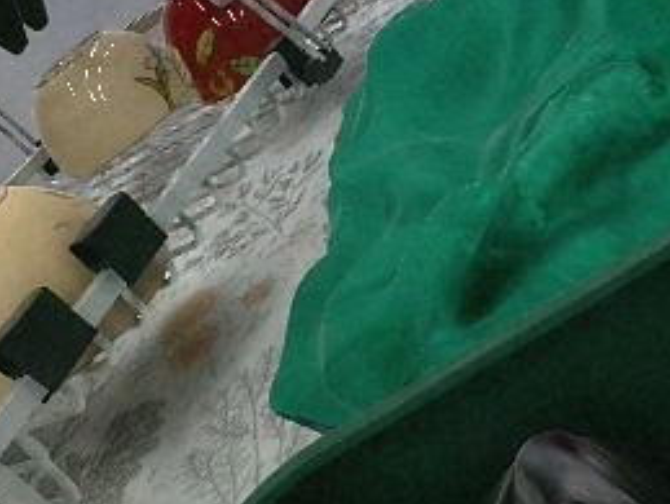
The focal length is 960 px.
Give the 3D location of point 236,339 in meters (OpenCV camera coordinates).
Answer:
(-0.043, 0.040, 0.450)

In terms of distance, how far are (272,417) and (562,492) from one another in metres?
0.242

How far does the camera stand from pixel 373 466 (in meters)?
0.173

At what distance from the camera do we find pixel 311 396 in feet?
0.934

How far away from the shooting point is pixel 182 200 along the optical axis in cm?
43.0

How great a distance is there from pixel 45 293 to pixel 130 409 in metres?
0.115

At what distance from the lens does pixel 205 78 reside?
0.603m

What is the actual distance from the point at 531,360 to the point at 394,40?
0.253 metres

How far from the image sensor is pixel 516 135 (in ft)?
0.913

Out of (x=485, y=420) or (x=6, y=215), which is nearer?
(x=485, y=420)

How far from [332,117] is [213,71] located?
0.248ft

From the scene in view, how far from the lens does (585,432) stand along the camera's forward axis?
0.545ft

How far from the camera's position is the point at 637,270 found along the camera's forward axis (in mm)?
149

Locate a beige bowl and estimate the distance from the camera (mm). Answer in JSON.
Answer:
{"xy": [112, 112], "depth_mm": 668}

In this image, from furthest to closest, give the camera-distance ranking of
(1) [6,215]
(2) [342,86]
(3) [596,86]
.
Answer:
1. (2) [342,86]
2. (1) [6,215]
3. (3) [596,86]

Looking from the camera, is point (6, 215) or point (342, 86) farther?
point (342, 86)

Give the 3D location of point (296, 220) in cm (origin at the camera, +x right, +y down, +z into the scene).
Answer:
(-1.9, -1.6, 51.4)

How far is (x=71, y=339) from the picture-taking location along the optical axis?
14.59 inches

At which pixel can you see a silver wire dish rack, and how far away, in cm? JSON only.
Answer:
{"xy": [122, 257], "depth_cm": 39.7}
